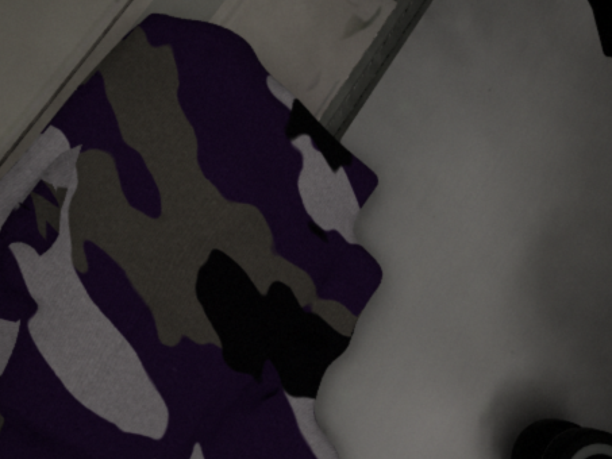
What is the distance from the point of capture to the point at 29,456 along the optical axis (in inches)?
11.28

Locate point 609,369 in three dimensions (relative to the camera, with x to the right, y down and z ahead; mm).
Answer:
(195, 90, 409)

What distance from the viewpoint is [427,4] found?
0.443 meters

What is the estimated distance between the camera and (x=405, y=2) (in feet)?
1.447

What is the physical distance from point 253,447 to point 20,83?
259mm

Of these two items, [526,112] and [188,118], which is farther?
[526,112]

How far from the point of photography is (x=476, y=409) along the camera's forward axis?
15.40 inches

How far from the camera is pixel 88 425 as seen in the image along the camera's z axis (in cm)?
29.1

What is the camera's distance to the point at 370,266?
1.218 ft

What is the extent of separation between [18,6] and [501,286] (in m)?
0.358

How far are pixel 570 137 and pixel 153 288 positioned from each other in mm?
306

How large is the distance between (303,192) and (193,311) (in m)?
0.089

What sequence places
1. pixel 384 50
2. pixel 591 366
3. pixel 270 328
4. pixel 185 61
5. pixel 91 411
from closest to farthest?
pixel 91 411
pixel 185 61
pixel 270 328
pixel 591 366
pixel 384 50

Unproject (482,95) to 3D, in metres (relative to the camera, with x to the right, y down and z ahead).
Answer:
(0.122, -0.093, 0.426)

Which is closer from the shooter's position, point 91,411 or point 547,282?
point 91,411

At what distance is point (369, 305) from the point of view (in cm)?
39.0

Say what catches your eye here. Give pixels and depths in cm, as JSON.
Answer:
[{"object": "purple camouflage folded clothing", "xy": [106, 350], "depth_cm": 28.6}]

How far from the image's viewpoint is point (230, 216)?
306 mm
